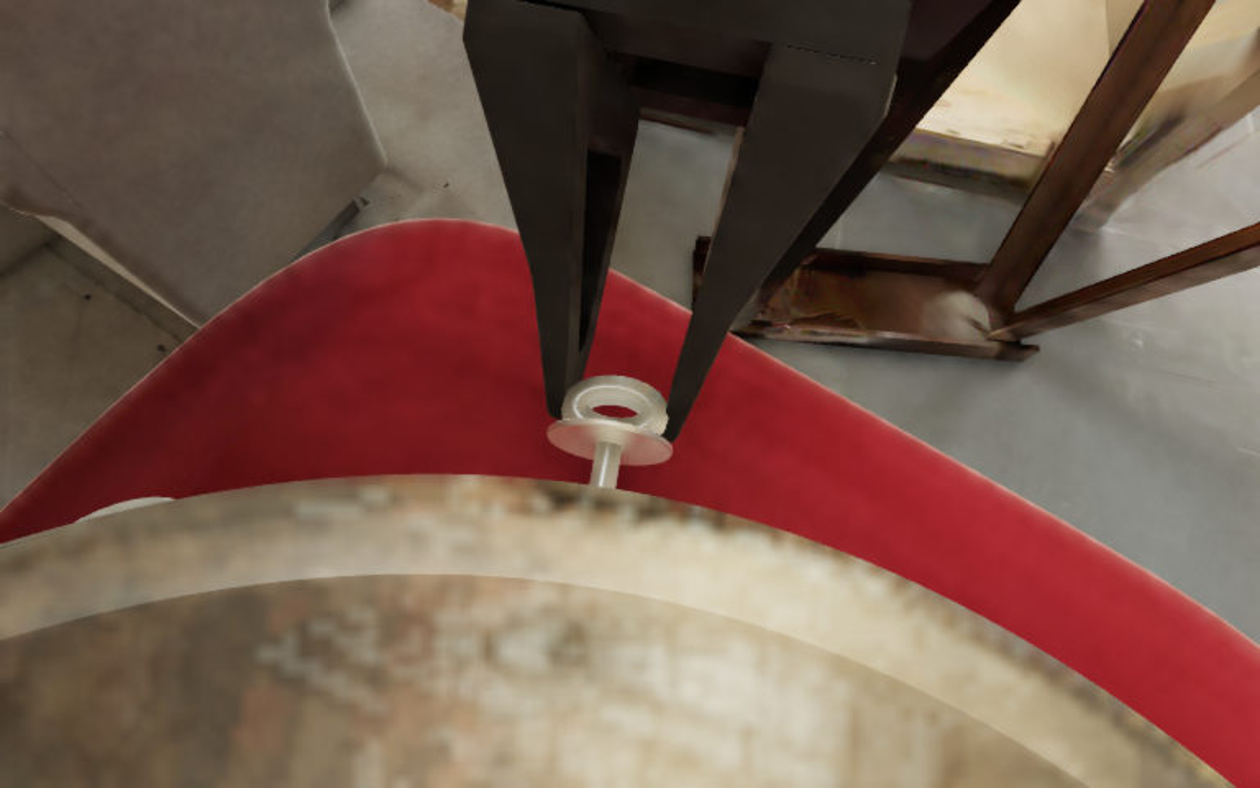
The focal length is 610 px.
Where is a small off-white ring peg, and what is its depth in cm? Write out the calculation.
Pixel: (617, 445)
Edges: (574, 384), (648, 464)
Apparent span = √((648 − 574)² + (464 − 384)²) = 109 px
True span ≈ 2.5 cm
Distance from the camera = focal length × true span ÷ apparent span = 610 × 2.5 ÷ 109 = 14.0 cm
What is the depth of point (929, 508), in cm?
19.9
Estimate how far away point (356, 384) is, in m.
0.19
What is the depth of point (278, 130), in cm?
33.4
